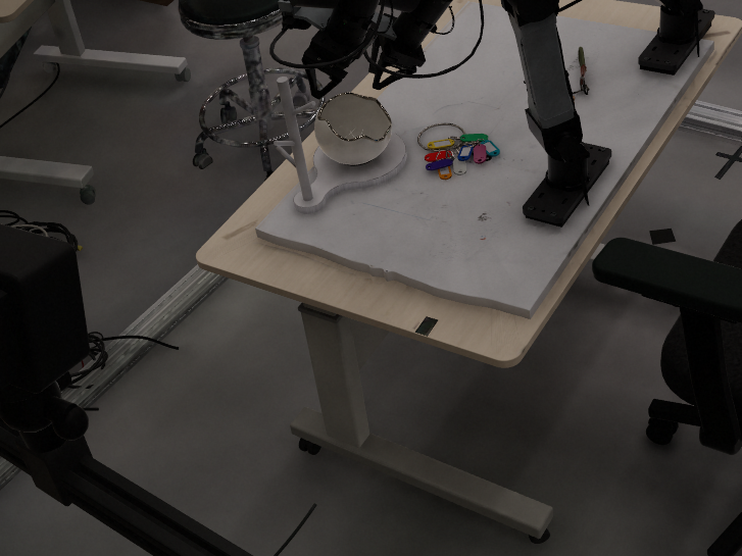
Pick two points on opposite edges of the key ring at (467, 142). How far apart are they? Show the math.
Actual span ≈ 11.8 cm
Opposite edges: (424, 157), (487, 137)
Span in pixels = sqrt((487 - 424)^2 + (157 - 137)^2) = 66 px
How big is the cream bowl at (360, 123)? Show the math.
Actual span ≈ 13.3 cm
Opposite edges: (315, 121), (390, 137)
Span in pixels = sqrt((390 - 315)^2 + (137 - 121)^2) = 77 px
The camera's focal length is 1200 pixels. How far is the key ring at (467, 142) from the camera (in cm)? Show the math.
Depth = focal length * actual span / span in pixels = 1200 * 11.8 / 66 = 214.5 cm
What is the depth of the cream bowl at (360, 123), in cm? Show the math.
Depth = focal length * actual span / span in pixels = 1200 * 13.3 / 77 = 207.3 cm
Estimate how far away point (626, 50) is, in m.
2.240
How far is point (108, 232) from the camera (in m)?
3.208
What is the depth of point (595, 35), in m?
2.297
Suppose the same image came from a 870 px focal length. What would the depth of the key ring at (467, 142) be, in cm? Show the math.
Depth = focal length * actual span / span in pixels = 870 * 11.8 / 66 = 155.5 cm
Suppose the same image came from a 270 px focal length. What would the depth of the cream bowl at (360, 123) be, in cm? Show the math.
Depth = focal length * actual span / span in pixels = 270 * 13.3 / 77 = 46.6 cm
